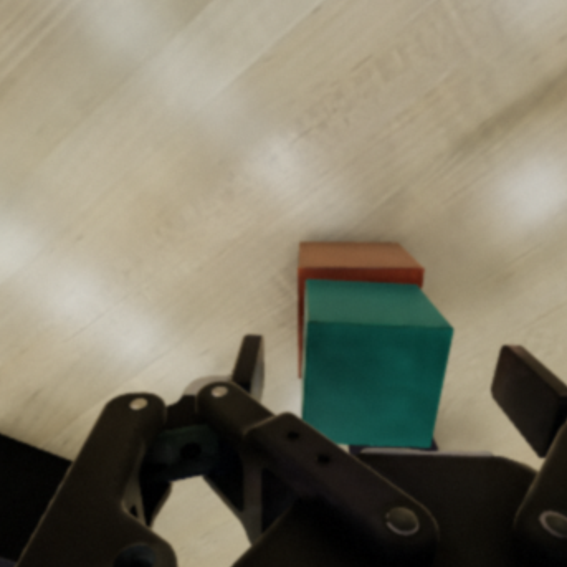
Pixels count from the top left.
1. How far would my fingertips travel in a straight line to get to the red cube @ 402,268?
0.032 m
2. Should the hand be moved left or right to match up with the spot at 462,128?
right
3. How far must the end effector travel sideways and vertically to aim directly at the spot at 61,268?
left by 0.150 m; up by 0.016 m
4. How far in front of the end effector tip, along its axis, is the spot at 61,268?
0.060 m
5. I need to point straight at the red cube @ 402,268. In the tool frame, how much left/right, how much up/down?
right by 0.010 m; up by 0.029 m
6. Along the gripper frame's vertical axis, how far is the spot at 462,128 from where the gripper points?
up by 0.080 m
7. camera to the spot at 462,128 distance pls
0.192 m
